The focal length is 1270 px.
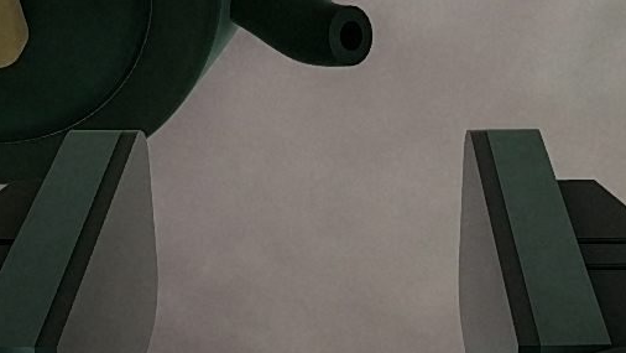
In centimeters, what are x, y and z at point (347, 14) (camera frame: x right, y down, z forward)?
(0.6, -2.9, 22.4)

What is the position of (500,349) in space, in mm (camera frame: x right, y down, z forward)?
(15, 13, 99)

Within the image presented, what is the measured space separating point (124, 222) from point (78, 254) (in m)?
0.013

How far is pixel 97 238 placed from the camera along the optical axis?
103 millimetres

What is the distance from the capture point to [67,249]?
10.2cm

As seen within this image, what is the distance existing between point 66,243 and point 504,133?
0.042 m

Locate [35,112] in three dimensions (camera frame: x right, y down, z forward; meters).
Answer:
(-0.049, -0.012, 0.228)

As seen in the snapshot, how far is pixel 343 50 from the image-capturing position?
0.735ft

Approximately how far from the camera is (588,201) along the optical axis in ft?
0.377

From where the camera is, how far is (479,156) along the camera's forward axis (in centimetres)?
11.4

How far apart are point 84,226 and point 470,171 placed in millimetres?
36

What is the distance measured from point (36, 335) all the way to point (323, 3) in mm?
144

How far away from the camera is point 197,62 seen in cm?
23.1

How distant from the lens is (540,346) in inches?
3.53

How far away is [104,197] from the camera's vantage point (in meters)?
0.109

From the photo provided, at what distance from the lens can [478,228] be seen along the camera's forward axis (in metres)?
0.113

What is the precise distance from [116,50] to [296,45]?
0.032 m

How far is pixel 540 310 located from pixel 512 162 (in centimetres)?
2.3
